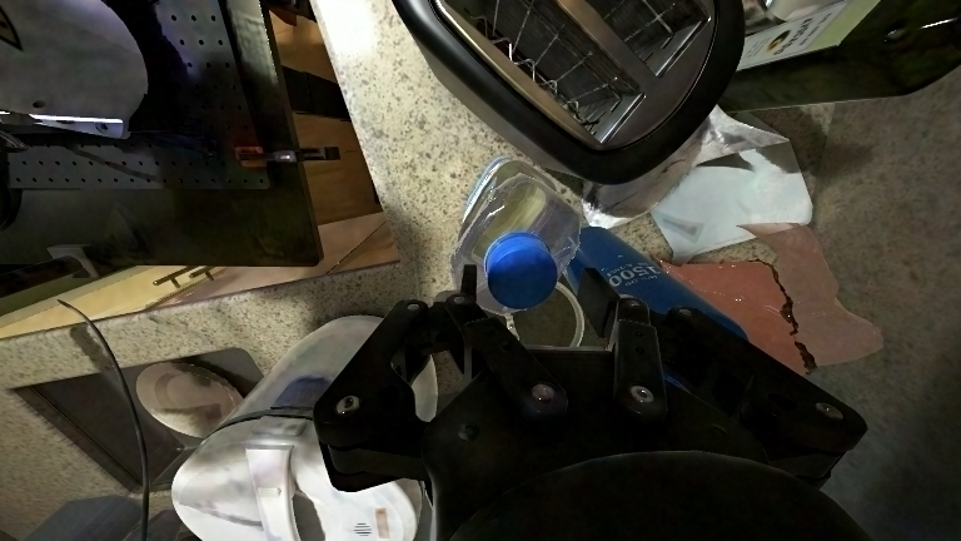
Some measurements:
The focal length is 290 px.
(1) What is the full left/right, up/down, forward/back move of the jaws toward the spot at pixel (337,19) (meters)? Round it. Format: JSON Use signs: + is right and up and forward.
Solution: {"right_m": -0.19, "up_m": 0.20, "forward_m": 0.27}
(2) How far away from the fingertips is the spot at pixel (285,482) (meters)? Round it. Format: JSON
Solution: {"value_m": 0.30}
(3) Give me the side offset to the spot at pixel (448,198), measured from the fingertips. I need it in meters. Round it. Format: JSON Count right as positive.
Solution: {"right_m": -0.07}
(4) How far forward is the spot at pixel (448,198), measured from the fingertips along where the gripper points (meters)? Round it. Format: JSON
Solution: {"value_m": 0.27}
